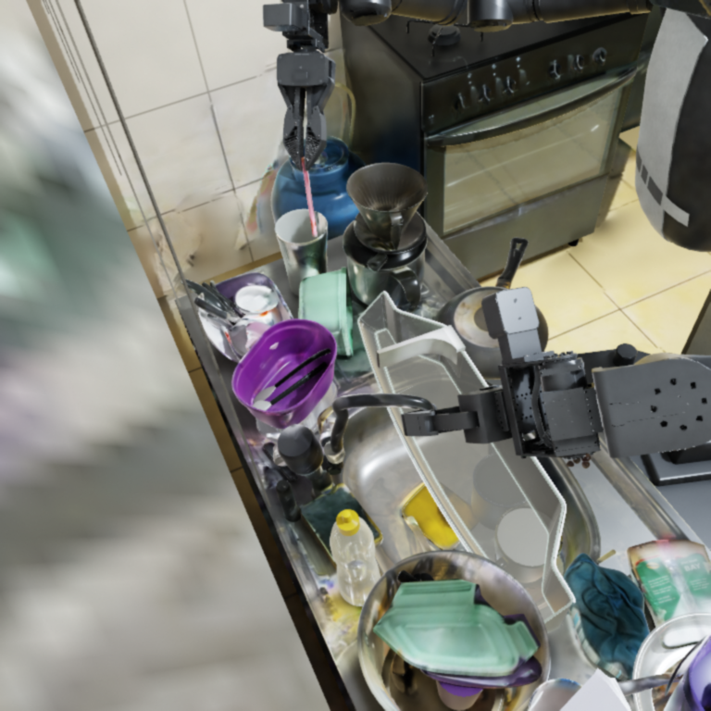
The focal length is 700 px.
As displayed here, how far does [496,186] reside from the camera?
2078 mm

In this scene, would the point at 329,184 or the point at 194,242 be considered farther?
the point at 194,242

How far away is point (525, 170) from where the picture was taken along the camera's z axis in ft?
6.833

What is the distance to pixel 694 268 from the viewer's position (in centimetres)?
242.9

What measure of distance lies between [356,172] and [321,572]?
68.0 centimetres

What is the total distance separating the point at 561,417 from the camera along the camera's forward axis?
0.652 metres

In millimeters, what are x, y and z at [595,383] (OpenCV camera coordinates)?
(208, 24, 602)

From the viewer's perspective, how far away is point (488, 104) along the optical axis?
1.814 metres

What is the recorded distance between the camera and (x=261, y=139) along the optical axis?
7.464 feet

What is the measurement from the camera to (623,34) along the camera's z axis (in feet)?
6.160

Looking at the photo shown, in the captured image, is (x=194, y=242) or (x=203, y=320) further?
(x=194, y=242)

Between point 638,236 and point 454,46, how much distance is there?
1145 millimetres

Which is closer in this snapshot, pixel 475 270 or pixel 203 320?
pixel 203 320

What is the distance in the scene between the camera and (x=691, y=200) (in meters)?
0.980

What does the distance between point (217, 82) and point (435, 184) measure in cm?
72.7

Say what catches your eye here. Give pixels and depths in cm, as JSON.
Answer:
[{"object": "mint green container", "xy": [453, 606], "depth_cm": 88.6}, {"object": "oven door", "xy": [482, 181], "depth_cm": 203.9}, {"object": "black tap spout", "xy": [395, 399], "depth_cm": 89.4}]

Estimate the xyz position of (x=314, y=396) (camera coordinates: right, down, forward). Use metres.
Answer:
(-0.066, 0.066, 1.110)

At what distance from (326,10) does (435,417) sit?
66.9 cm
